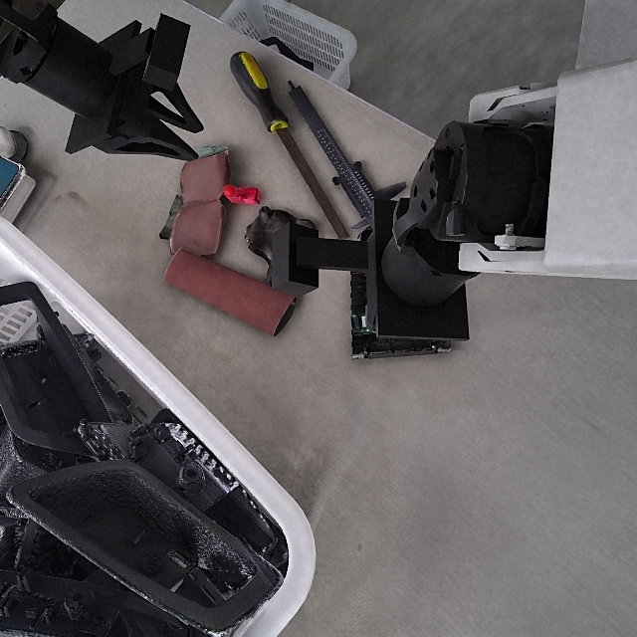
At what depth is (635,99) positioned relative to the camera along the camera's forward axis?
266 millimetres

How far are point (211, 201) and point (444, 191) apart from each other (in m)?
0.423

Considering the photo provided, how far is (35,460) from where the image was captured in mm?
578

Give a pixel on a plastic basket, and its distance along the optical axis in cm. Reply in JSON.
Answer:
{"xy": [251, 8], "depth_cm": 159.2}

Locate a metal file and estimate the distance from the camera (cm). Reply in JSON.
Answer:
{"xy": [257, 93], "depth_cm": 71.7}

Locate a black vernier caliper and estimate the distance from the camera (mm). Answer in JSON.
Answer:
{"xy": [355, 189], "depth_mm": 676}

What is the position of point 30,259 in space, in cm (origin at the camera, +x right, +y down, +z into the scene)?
(-26.3, -5.4, 59.4)

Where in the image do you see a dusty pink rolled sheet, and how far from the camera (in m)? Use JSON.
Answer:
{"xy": [182, 272], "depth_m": 0.695}

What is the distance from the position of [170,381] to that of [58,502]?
4.95 inches

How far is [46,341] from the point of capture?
2.140ft

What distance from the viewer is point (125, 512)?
0.533 metres

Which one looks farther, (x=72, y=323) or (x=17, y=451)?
(x=72, y=323)

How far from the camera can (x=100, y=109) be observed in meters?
0.518

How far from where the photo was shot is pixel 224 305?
67.5 cm

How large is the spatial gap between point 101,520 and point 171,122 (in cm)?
35.2

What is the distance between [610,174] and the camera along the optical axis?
274 mm

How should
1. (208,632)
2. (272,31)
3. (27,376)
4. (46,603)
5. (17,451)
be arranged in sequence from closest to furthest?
(208,632), (46,603), (17,451), (27,376), (272,31)

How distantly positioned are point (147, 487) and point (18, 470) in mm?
145

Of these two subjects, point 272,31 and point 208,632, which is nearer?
point 208,632

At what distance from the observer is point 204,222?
70.3 centimetres

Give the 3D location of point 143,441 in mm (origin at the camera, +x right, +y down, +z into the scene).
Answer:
(-147, 103, 548)
